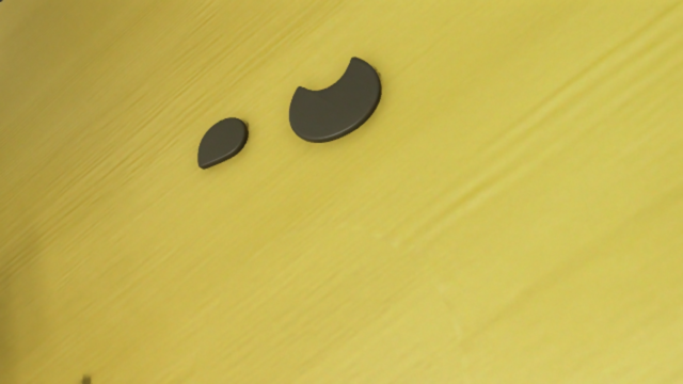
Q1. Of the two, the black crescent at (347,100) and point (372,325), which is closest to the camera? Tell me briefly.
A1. Point (372,325) is closer to the camera.

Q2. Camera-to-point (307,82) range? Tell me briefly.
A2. The depth is 0.205 m.

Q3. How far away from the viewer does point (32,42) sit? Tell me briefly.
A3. Maybe 0.358 m.

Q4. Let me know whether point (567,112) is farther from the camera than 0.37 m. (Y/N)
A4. N

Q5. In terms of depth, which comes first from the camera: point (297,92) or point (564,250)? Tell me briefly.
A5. The nearer one is point (564,250).

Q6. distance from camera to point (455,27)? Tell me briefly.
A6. 0.182 m, roughly.

